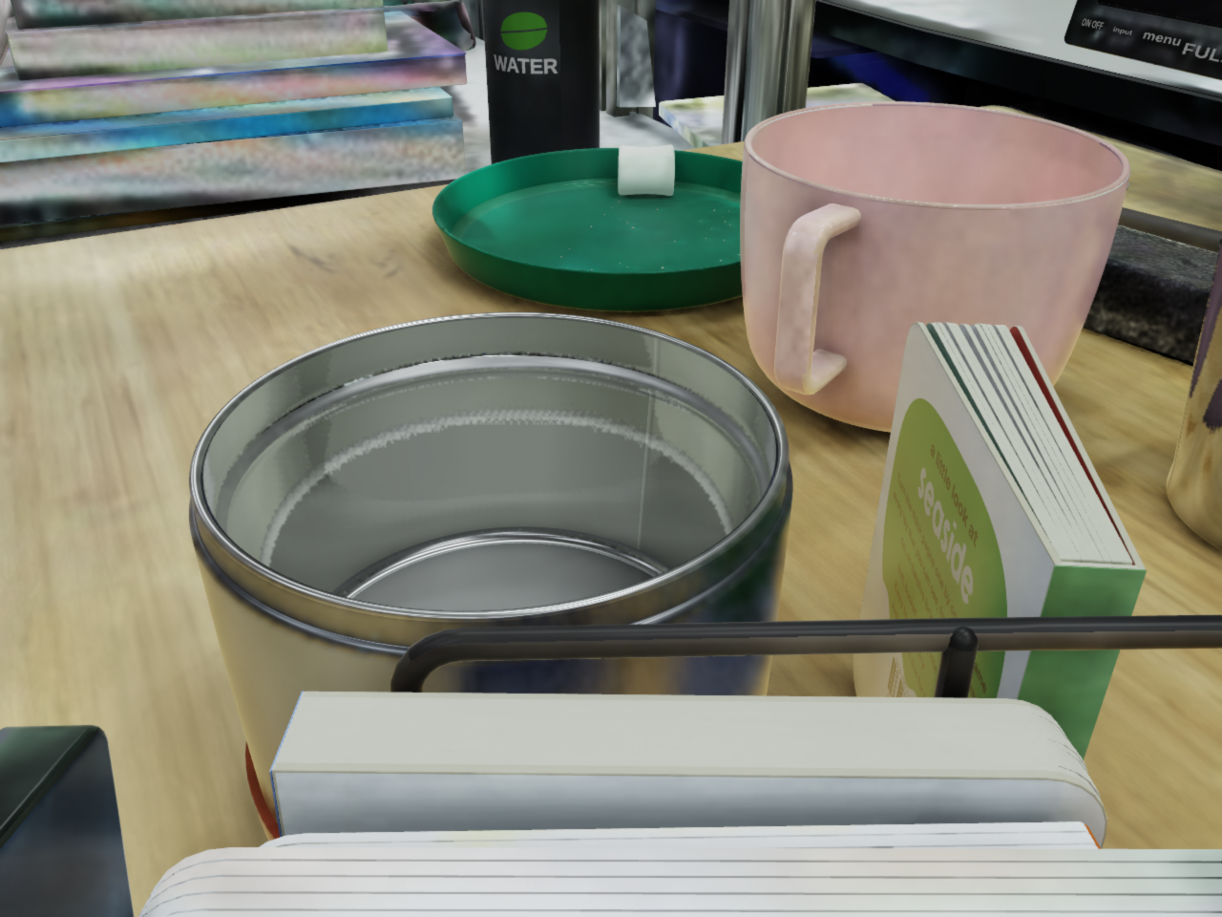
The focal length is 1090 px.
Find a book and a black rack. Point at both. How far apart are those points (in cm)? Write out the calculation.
Book: at (257, 172), depth ≈ 65.8 cm
Black rack: at (1157, 630), depth ≈ 12.6 cm
Difference across the image ≈ 33.6 cm
Depth difference = 65.8 - 12.6 = 53.2 cm
Total distance = √(difference across the image² + depth difference²) = √(33.6² + 53.2²) = 62.9 cm
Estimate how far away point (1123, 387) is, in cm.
41.4
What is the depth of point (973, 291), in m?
0.332
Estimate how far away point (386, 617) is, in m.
0.165
